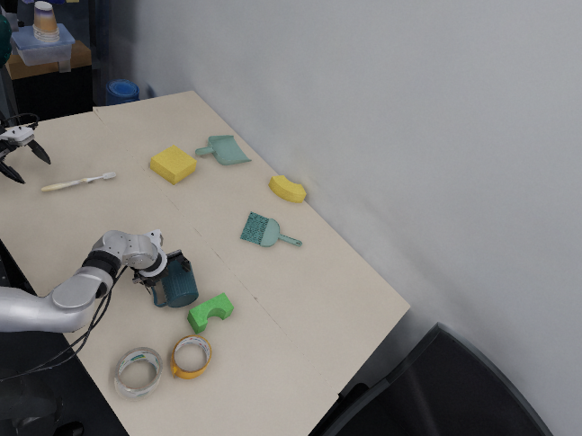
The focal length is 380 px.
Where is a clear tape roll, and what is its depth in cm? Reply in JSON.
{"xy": [125, 361], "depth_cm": 82.7}
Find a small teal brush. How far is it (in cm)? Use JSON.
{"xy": [273, 225], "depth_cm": 126.8}
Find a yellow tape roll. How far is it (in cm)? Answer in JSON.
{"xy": [184, 340], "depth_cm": 90.4}
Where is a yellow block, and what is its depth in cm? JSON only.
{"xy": [167, 167], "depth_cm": 121.3}
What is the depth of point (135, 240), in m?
0.78
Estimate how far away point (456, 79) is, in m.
0.92
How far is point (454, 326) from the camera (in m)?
1.19
